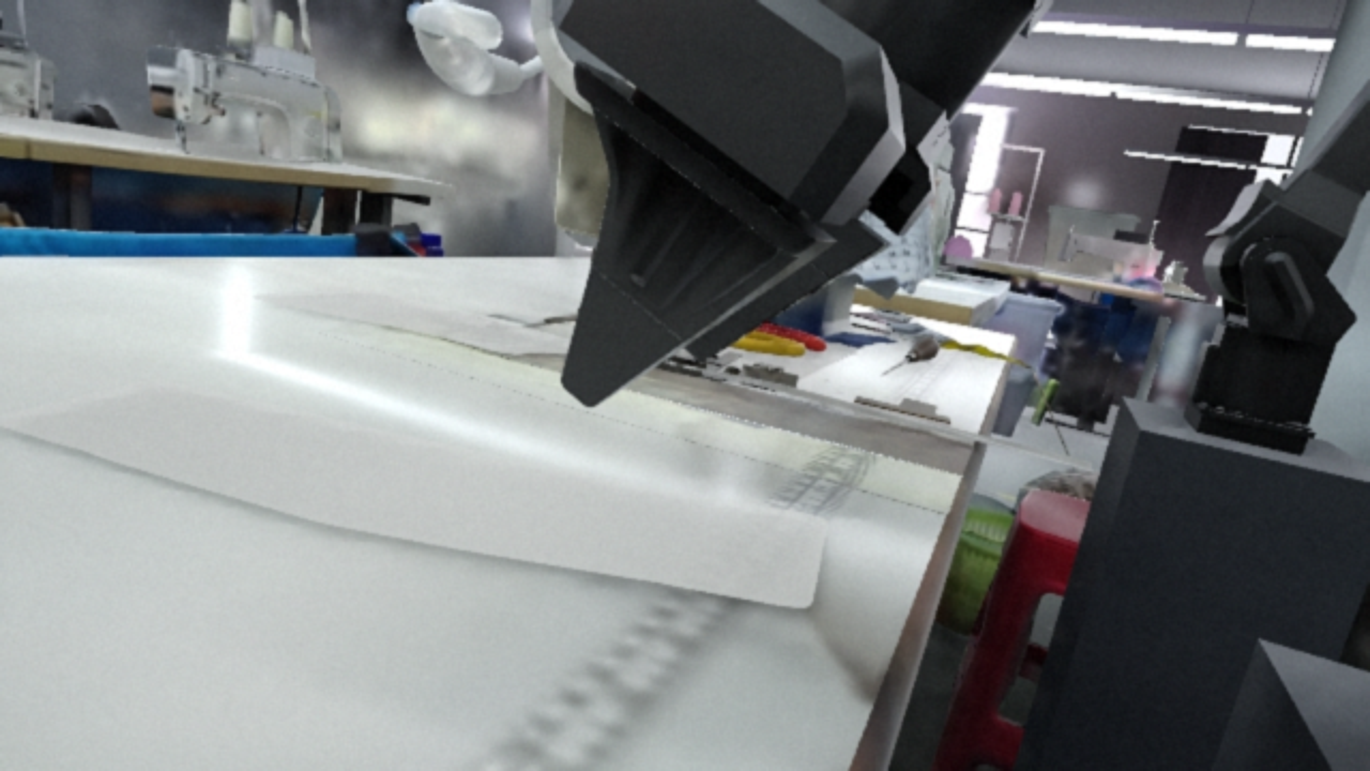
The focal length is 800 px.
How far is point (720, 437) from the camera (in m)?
0.34
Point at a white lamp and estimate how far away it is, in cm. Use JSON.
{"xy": [457, 52], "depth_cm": 40.3}
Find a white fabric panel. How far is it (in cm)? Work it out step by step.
Pixel: (212, 433)
Edge pixels: (30, 406), (819, 571)
Apparent size = sqrt((819 - 30)**2 + (571 - 406)**2) = 806 px
Actual size ~ 24.0 cm
Distance from the camera = focal length * actual size / apparent size = 800 * 24.0 / 806 = 23.8 cm
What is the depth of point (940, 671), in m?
1.67
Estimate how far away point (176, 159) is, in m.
1.67
